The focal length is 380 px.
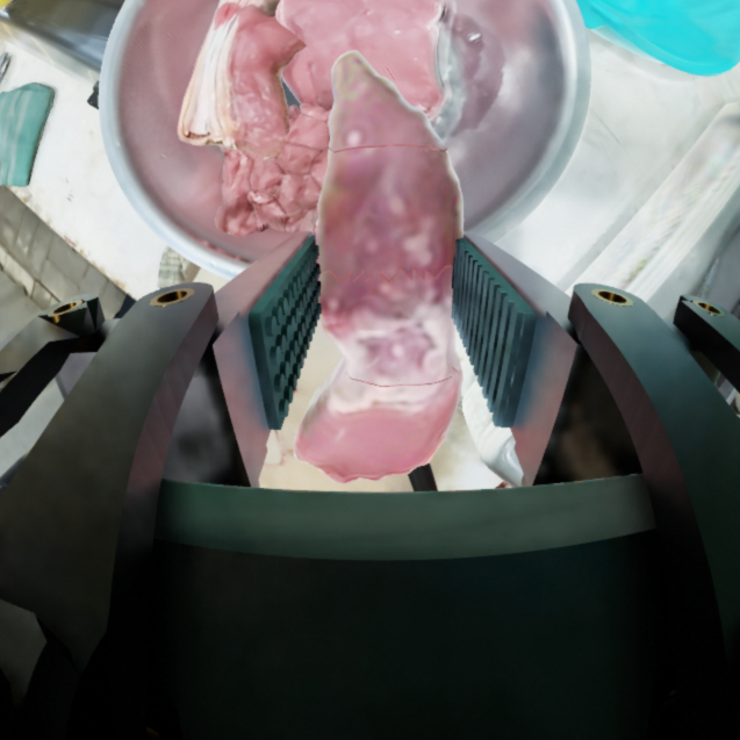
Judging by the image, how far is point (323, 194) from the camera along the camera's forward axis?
91 mm

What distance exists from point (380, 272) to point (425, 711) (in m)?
0.09

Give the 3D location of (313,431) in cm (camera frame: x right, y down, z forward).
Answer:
(-2.0, 2.1, 13.0)

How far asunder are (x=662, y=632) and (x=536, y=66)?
276mm

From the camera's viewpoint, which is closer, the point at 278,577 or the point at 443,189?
the point at 278,577

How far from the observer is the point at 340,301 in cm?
10.2

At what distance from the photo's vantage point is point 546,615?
0.050 feet

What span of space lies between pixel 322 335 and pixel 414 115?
0.757 feet

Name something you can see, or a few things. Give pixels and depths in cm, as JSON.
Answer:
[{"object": "raw meat slice", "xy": [379, 110], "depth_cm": 7.5}, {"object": "raw meat chunk", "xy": [270, 208], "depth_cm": 23.5}]

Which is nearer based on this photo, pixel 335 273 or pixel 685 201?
pixel 335 273

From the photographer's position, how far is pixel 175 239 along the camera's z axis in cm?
21.5

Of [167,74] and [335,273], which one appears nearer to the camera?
[335,273]

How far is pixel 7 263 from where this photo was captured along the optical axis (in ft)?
3.30

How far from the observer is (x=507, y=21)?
0.17 metres

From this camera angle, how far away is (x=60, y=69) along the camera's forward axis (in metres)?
0.26

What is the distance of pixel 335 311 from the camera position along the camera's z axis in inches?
4.10

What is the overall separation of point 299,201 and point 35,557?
0.25 meters

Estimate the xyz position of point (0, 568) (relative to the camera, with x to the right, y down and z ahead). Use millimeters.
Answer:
(-19, 10, 11)
